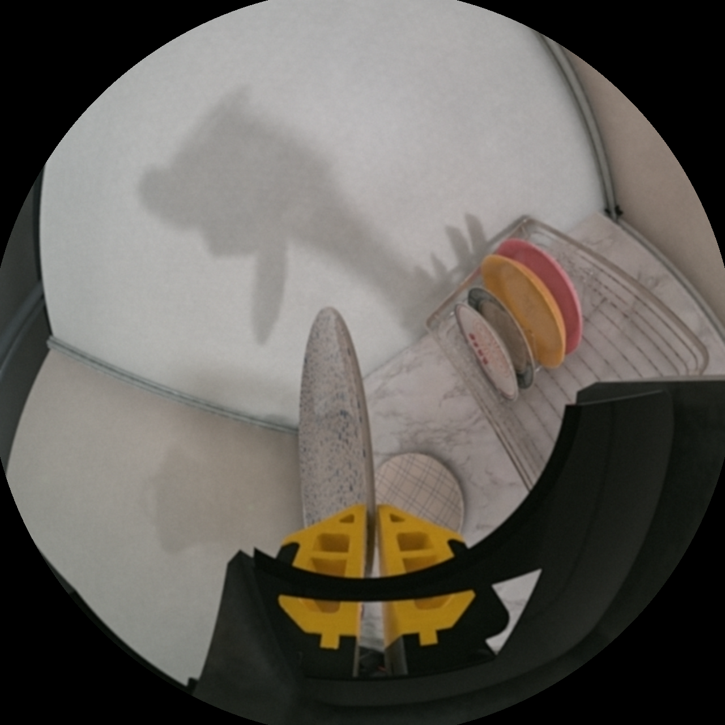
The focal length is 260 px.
How much distance separates the camera from the large grey speckled plate at (347,456)? Measure in m.

0.149 metres

How much distance separates the camera from pixel (260,546)? Measure in m.

0.610 metres

How much distance separates the camera from the metal wire dish rack at (439,308)? Measure in m.

0.463 metres

